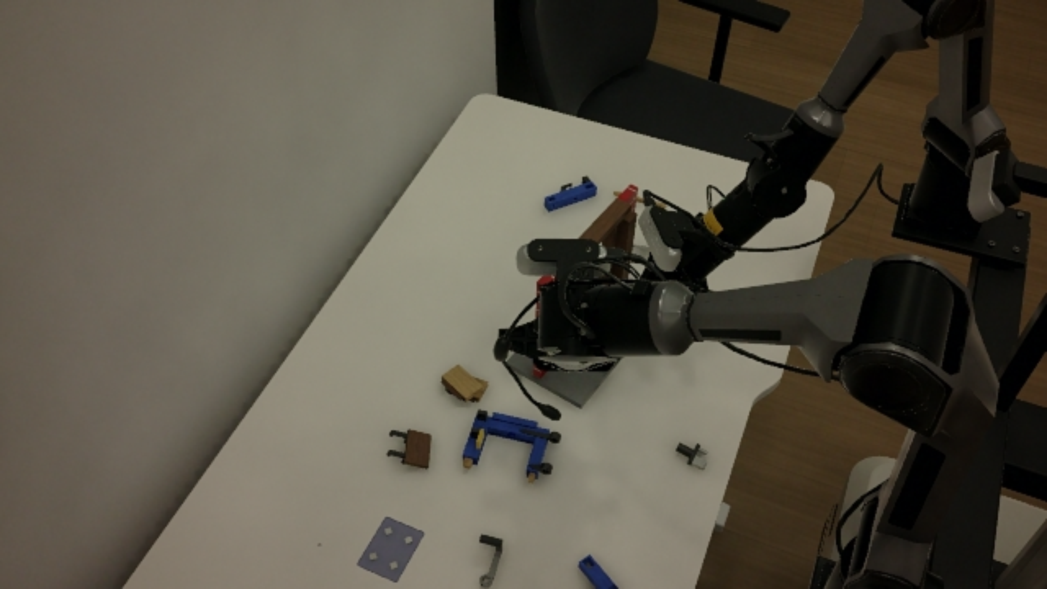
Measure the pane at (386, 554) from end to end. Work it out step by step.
Physical size ≈ 6.5 cm
Edges: (376, 573), (405, 523)
Size in the image = √((405 − 376)² + (573 − 523)²) = 58 px
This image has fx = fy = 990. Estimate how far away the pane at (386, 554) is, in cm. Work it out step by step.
Distance from the camera = focal length × physical size ÷ size in the image = 990 × 6.5 ÷ 58 = 110.9 cm
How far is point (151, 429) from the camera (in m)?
1.119
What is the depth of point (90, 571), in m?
1.093
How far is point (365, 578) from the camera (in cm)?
108.8
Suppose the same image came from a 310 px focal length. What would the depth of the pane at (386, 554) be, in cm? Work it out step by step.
Distance from the camera = focal length × physical size ÷ size in the image = 310 × 6.5 ÷ 58 = 34.7 cm
